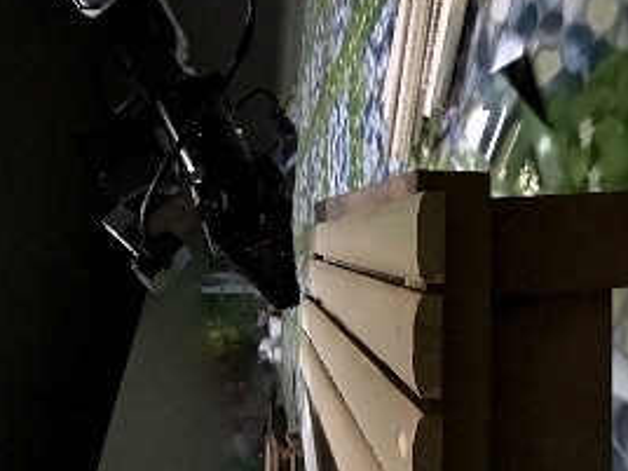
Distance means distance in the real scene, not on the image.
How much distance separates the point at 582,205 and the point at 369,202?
0.079 meters

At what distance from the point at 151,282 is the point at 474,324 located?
0.874ft

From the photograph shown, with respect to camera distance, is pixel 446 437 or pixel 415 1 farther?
pixel 415 1

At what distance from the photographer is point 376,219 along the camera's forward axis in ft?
0.518

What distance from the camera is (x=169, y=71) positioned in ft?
1.190

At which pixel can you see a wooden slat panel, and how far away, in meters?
(369, 404), 0.159 meters

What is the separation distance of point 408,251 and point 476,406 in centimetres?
6.3

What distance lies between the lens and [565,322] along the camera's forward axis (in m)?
0.172

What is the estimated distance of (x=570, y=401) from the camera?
0.567 feet

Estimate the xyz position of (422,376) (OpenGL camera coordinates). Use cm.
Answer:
(2.5, -3.3, -12.0)

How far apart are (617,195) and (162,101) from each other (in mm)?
339

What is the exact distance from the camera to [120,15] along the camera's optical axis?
353mm

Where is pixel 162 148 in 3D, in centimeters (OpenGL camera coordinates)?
(-13.2, 7.6, -40.0)

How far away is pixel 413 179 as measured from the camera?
154 mm

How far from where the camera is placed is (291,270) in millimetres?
371

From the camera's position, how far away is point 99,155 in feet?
1.283
